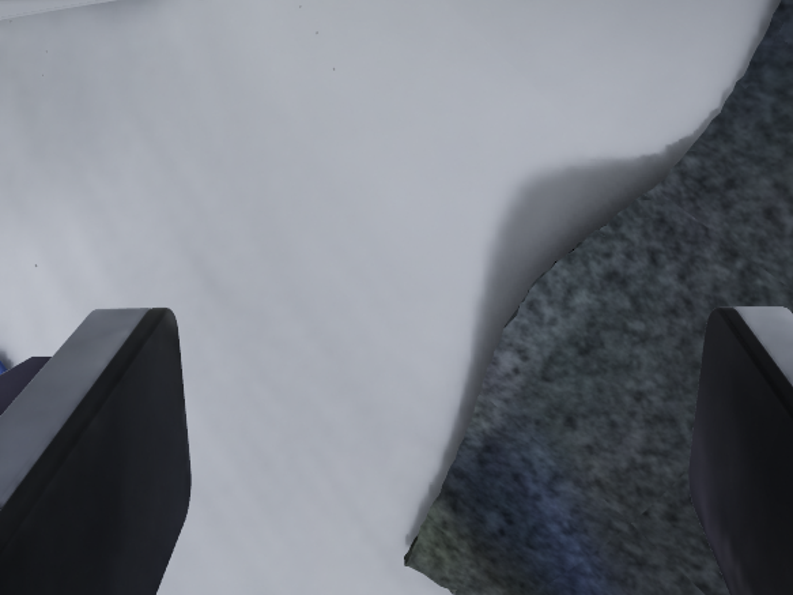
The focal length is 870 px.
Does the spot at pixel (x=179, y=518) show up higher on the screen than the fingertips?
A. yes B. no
B.
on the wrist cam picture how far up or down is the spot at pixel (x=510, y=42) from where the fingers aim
up 1.7 cm
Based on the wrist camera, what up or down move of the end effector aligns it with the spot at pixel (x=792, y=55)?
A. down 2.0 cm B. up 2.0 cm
B.
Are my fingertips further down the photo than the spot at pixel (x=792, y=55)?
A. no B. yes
B.
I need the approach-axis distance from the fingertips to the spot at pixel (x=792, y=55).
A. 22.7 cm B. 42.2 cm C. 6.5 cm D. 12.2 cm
C.
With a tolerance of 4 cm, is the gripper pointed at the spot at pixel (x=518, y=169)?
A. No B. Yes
B.
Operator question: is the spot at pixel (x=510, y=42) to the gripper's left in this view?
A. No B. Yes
A.
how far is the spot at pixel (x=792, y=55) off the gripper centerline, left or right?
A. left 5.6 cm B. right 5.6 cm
B.
